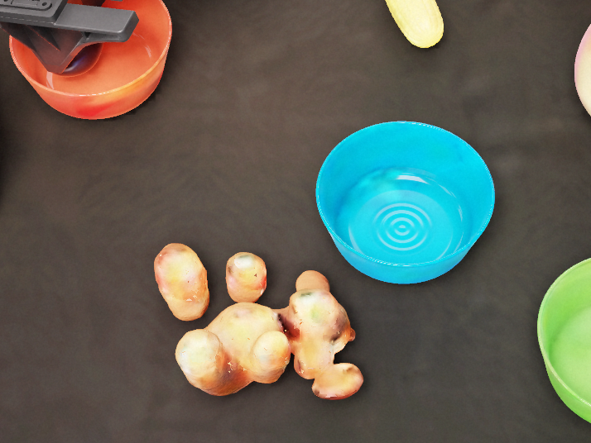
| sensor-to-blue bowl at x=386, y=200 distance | 92.5 centimetres |
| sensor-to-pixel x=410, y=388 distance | 84.7 centimetres |
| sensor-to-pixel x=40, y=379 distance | 85.8 centimetres |
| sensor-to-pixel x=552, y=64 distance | 99.5 centimetres |
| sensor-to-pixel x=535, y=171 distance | 94.0 centimetres |
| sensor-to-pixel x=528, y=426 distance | 83.0 centimetres |
